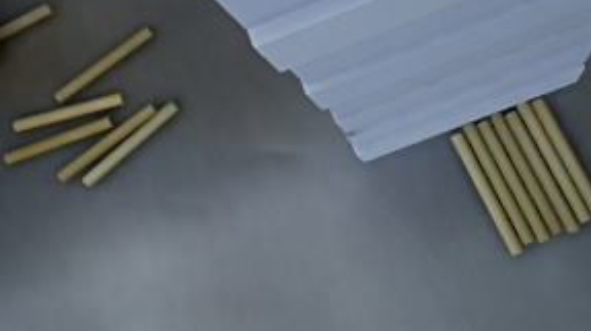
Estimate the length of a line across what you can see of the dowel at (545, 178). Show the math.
Actual size ≈ 9.1 cm
Opposite edges: (510, 113), (575, 232)
Size in the image = √((575 − 510)² + (232 − 113)²) = 136 px
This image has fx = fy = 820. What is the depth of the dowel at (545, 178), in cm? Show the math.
Distance = focal length × actual size / size in the image = 820 × 9.1 / 136 = 54.9 cm
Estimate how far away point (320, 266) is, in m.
0.586
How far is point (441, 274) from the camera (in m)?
0.568
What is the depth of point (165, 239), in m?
0.611
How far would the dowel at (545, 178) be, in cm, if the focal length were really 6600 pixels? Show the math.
Distance = focal length × actual size / size in the image = 6600 × 9.1 / 136 = 441.6 cm
